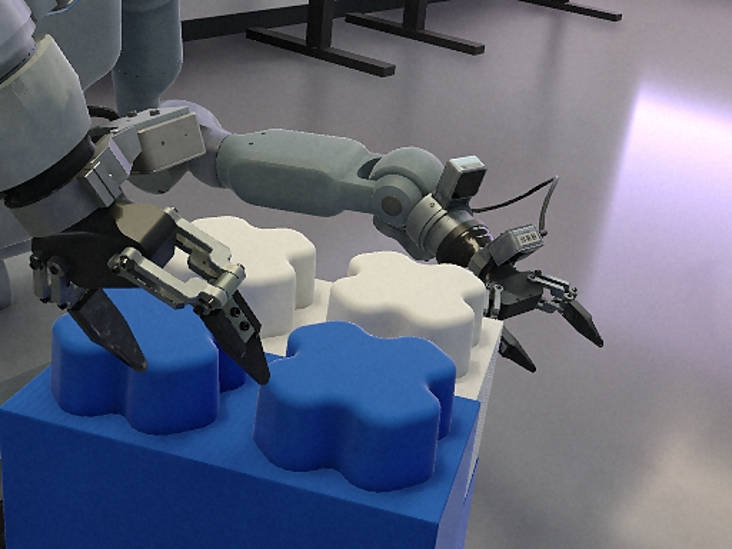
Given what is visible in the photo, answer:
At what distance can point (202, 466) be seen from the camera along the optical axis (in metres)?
0.642

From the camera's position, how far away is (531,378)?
1665 mm

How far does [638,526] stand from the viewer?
1338 millimetres

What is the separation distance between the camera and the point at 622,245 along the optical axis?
2.236 metres

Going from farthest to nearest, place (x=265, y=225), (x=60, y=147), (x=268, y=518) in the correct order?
1. (x=265, y=225)
2. (x=268, y=518)
3. (x=60, y=147)

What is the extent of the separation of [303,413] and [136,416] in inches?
4.76

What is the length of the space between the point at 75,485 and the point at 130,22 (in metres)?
0.602

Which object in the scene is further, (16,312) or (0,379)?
(16,312)

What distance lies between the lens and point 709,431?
5.156 ft

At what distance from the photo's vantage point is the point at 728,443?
1.543 metres

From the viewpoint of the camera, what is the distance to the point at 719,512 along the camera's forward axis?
1384mm

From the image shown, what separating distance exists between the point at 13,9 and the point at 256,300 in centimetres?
38.1

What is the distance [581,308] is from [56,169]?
0.719 m

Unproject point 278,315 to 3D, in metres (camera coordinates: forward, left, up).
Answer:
(0.798, 0.071, -0.033)

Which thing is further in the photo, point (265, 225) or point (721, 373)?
point (265, 225)

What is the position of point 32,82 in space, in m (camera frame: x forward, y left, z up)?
(0.438, 0.148, 0.085)

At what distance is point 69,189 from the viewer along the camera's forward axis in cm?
46.8

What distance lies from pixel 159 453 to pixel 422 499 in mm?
175

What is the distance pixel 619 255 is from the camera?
2.182 m

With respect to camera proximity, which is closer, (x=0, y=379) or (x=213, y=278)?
(x=213, y=278)

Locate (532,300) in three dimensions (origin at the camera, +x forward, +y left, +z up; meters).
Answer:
(1.062, -0.179, -0.028)

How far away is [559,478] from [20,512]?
2.937ft

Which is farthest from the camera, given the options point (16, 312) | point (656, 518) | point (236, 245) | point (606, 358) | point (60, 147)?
point (606, 358)
